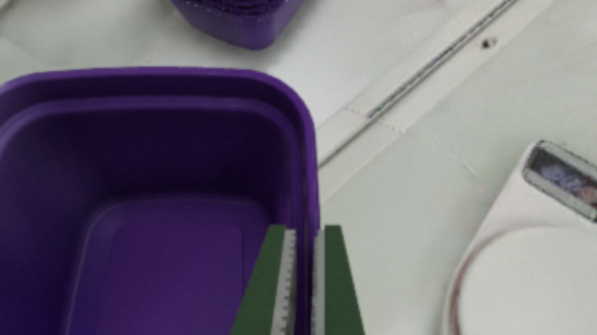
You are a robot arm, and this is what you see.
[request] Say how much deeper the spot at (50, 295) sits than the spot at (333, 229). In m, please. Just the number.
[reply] 0.070
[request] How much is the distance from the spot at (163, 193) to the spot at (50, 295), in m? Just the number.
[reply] 0.061
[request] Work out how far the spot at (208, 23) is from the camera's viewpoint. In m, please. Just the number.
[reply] 0.477
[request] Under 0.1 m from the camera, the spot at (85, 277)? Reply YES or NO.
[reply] NO
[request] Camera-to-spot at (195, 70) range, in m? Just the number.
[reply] 0.217
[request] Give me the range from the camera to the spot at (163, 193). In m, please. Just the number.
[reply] 0.273
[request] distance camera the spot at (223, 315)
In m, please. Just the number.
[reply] 0.248
